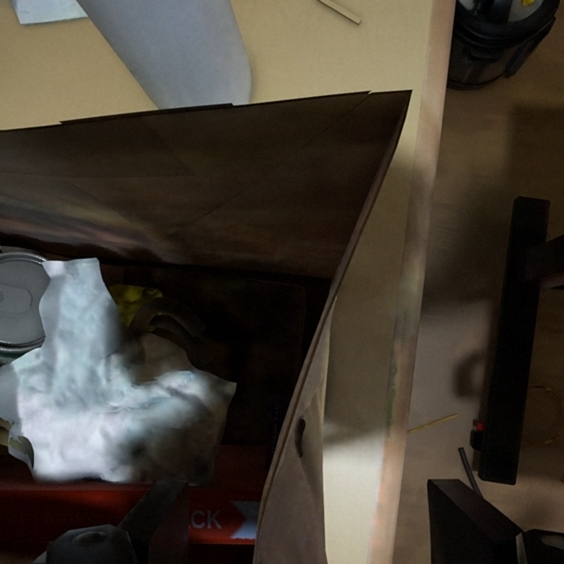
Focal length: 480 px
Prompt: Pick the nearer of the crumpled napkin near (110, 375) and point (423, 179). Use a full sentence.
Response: Between the crumpled napkin near (110, 375) and point (423, 179), the one closer to the camera is the crumpled napkin near (110, 375).

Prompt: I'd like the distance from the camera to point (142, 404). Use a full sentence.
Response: Point (142, 404) sits 261 mm from the camera.

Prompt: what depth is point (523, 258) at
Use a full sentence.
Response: The scene depth at point (523, 258) is 1120 mm.

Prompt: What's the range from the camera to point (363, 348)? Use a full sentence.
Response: The picture puts point (363, 348) at a depth of 468 mm.

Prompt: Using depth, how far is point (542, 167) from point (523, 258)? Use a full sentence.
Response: The segment joining point (542, 167) and point (523, 258) has a length of 279 mm.

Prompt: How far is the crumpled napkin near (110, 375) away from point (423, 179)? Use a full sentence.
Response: The real-world distance between the crumpled napkin near (110, 375) and point (423, 179) is approximately 360 mm.

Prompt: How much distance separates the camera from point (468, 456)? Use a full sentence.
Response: From the lens, point (468, 456) is about 1164 mm away.

